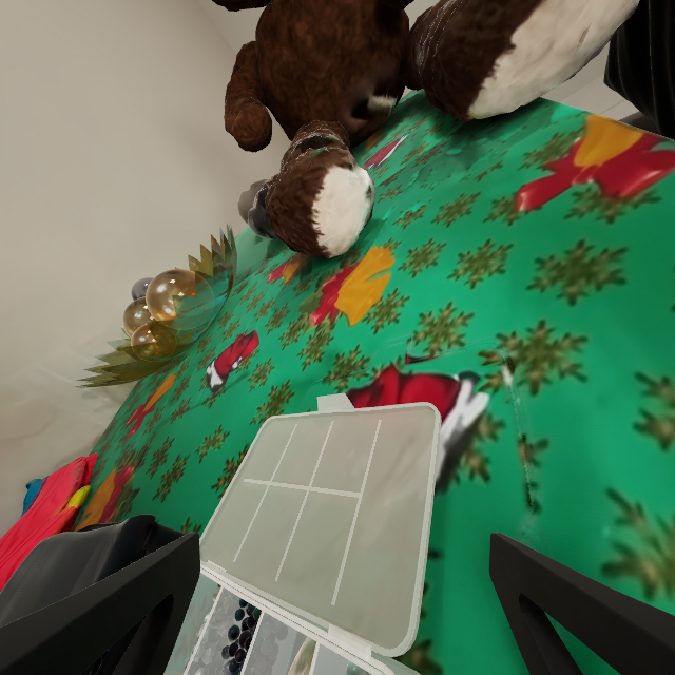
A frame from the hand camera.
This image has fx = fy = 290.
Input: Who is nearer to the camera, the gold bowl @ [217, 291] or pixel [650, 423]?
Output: pixel [650, 423]
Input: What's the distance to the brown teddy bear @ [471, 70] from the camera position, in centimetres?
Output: 29.0 centimetres
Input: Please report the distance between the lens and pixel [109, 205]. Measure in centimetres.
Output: 76.9 centimetres
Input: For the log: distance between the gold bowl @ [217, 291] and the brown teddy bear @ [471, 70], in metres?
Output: 0.422 metres
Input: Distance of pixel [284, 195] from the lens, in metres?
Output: 0.311 metres
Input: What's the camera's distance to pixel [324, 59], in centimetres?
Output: 53.7 centimetres
